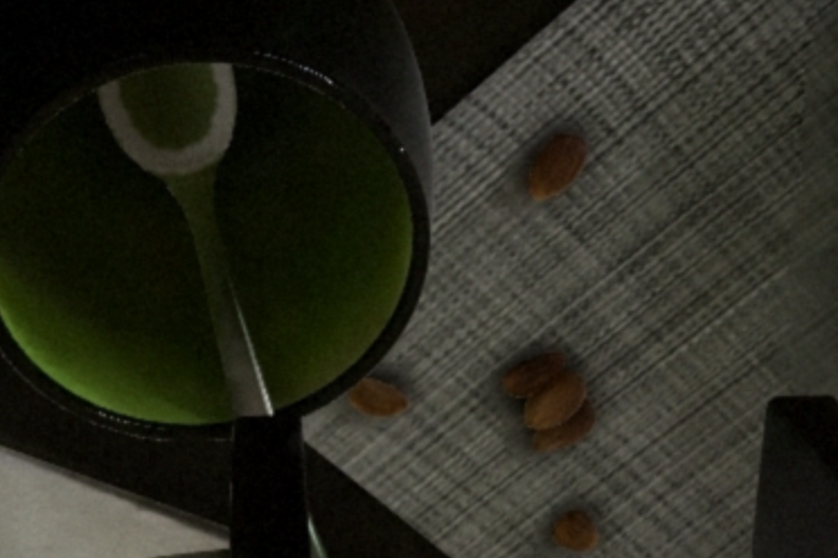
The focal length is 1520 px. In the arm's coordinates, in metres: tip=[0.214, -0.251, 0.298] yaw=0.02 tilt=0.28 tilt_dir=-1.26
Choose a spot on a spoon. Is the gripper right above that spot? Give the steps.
Spoon: pixel (185, 124)
Where the gripper would land: above the picture
Offset right in the picture: about -0.027 m
Offset up in the picture: about -0.054 m
Picture right, in the arm's axes = (cos(yaw), sin(yaw)) = (cos(0.02), sin(0.02)) = (1.000, 0.020)
Picture up, in the arm's axes = (-sin(yaw), cos(yaw)) = (-0.020, 1.000)
Move = offset right * picture right + offset up * picture up = -0.027 * (1.000, 0.020) + (-0.054) * (-0.020, 1.000) = (-0.026, -0.055) m
New position = tip + move = (0.214, -0.251) + (-0.026, -0.055) = (0.188, -0.306) m
Distance to move = sqrt((-0.026)^2 + (-0.055)^2) = 0.061 m
Lined up (within 0.02 m)? 0.061 >= 0.02, so no
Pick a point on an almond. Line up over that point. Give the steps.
Almond: pixel (586, 410)
Where the gripper would land: above the picture
Offset right in the picture: about 0.089 m
Offset up in the picture: about -0.176 m
Picture right, in the arm's axes = (cos(yaw), sin(yaw)) = (cos(0.02), sin(0.02)) = (1.000, 0.020)
Picture up, in the arm's axes = (-sin(yaw), cos(yaw)) = (-0.020, 1.000)
Move = offset right * picture right + offset up * picture up = 0.089 * (1.000, 0.020) + (-0.176) * (-0.020, 1.000) = (0.093, -0.174) m
New position = tip + move = (0.214, -0.251) + (0.093, -0.174) = (0.307, -0.425) m
Distance to move = sqrt(0.093^2 + (-0.174)^2) = 0.197 m
Already lined up (within 0.02 m)? 0.197 >= 0.02, so no
